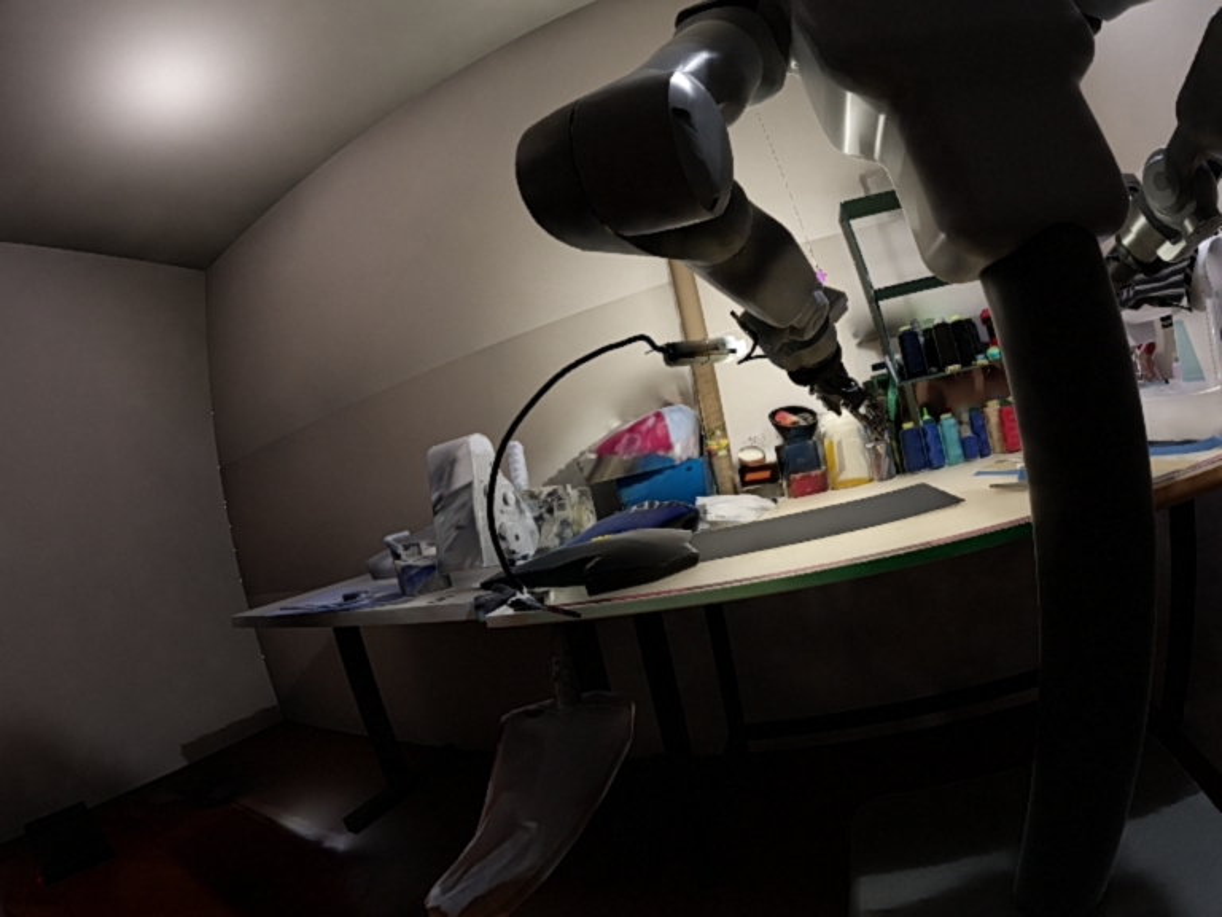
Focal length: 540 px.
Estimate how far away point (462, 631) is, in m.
1.720
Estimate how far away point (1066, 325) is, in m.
0.313
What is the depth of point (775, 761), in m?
1.293
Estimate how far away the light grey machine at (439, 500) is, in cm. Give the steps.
True size ≈ 29.6 cm
Edge pixels: (436, 446), (444, 590)
Size in the image = √((444 − 436)² + (590 − 446)²) = 144 px
Depth = focal length × true size / size in the image = 540 × 29.6 / 144 = 111.0 cm
